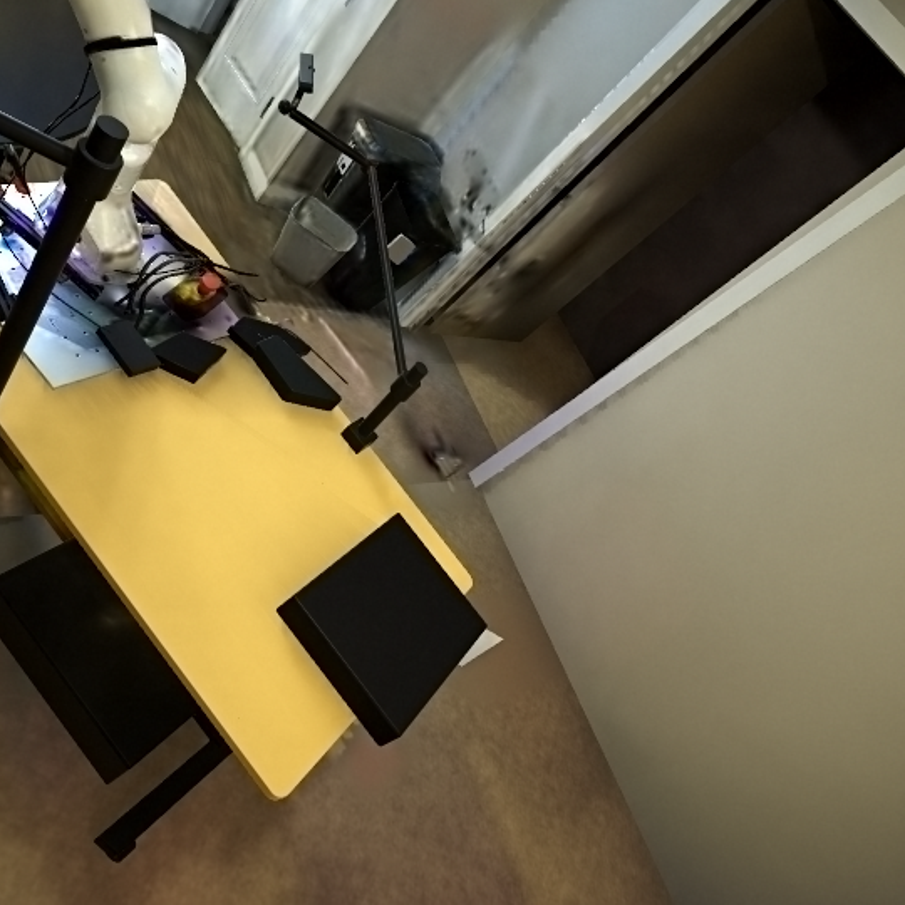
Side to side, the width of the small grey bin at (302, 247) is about 1 ft.
